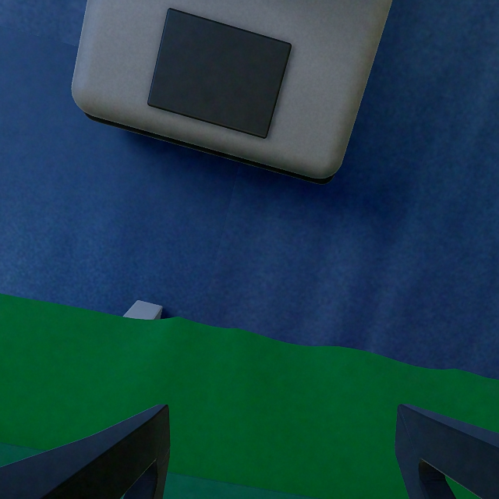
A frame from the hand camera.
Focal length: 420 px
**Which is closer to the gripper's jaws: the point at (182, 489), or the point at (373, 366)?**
The point at (182, 489).

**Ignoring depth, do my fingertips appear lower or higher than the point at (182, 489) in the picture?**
Higher.

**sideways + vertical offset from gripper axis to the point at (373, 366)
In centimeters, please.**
Right: 10.8 cm and down: 11.4 cm.

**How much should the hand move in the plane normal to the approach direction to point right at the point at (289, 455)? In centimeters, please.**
Right: 1.5 cm and down: 9.8 cm.

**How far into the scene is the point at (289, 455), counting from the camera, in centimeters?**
24.4 cm.

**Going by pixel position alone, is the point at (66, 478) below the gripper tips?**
Yes.

